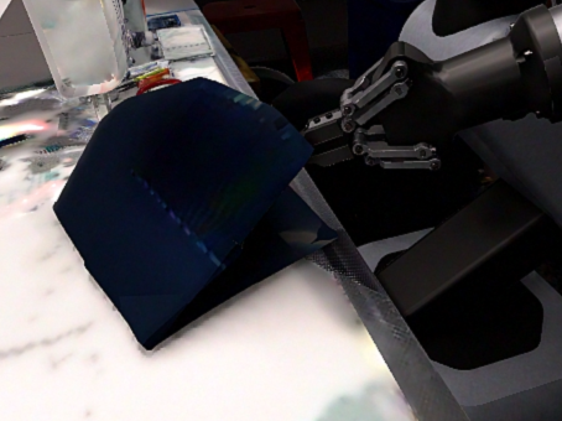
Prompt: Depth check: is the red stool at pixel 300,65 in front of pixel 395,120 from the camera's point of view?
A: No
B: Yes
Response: A

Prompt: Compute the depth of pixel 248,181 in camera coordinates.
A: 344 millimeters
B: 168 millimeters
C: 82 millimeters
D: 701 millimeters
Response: A

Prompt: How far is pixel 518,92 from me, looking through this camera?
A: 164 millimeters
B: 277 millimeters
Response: B

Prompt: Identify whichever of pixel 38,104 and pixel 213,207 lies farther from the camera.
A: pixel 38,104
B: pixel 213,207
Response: A

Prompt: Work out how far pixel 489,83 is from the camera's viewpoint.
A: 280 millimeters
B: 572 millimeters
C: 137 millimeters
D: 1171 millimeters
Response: A

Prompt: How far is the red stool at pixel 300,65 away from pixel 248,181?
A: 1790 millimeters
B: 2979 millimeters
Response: A

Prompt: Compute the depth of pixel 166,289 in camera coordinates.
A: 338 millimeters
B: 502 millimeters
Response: A

